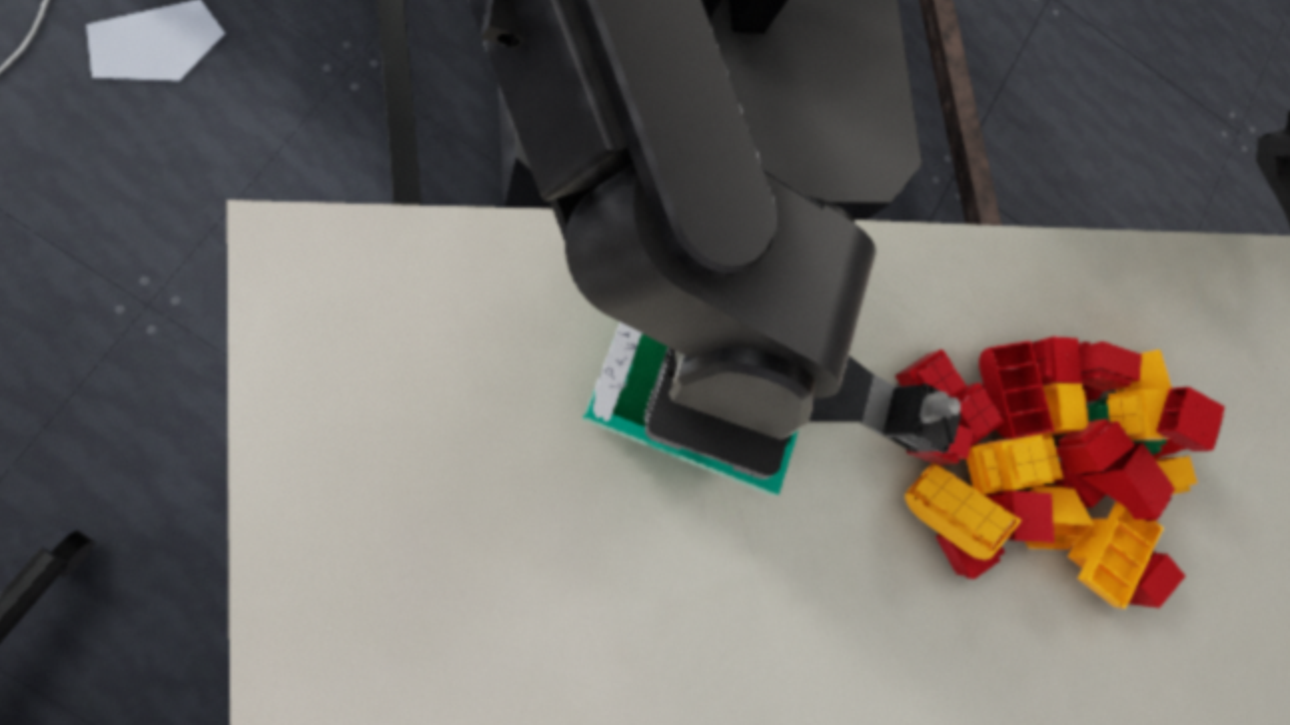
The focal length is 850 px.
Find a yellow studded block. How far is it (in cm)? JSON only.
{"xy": [1021, 456], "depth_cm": 56.3}
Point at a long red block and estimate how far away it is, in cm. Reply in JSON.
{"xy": [999, 376], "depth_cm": 58.4}
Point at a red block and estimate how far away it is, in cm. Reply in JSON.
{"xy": [1077, 454], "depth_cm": 57.0}
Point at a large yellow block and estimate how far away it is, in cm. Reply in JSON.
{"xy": [963, 524], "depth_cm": 54.0}
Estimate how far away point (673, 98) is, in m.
0.27
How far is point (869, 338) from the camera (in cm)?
59.5
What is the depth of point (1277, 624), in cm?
61.7
